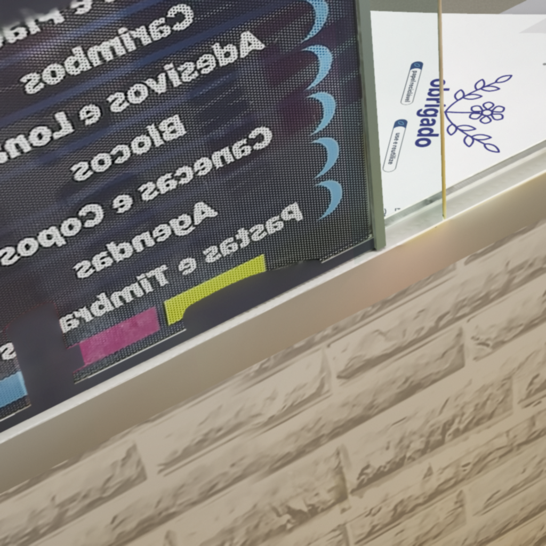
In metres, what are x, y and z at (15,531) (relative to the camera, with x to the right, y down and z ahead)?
(-0.207, 0.209, 1.355)

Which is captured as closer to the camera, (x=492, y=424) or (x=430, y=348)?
(x=430, y=348)

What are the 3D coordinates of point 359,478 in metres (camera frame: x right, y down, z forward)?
(0.081, 0.192, 1.570)

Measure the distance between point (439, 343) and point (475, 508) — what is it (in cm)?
28.4

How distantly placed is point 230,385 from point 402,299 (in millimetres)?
169

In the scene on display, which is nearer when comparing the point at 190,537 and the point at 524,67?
the point at 190,537

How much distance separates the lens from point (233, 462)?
1452 millimetres

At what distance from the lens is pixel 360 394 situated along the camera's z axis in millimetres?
1488

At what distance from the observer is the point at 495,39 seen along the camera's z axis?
1975 mm

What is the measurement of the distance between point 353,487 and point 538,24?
0.682 m

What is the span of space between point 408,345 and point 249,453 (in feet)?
0.554

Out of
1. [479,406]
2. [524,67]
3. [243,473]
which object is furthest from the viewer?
[524,67]

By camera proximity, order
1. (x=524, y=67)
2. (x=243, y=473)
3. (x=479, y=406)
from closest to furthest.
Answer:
(x=243, y=473)
(x=479, y=406)
(x=524, y=67)

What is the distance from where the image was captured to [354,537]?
1.630m

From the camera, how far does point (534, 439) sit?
1.693 meters

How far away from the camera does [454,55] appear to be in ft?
6.433

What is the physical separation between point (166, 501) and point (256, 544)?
14.5 centimetres

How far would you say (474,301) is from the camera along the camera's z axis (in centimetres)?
149.3

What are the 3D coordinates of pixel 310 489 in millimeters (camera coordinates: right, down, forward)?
(34, 198, 1539)

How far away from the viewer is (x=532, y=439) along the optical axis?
169.1 cm

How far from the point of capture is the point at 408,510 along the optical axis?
165.1cm

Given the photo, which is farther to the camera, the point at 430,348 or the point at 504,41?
the point at 504,41

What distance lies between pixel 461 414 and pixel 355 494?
12.6 centimetres
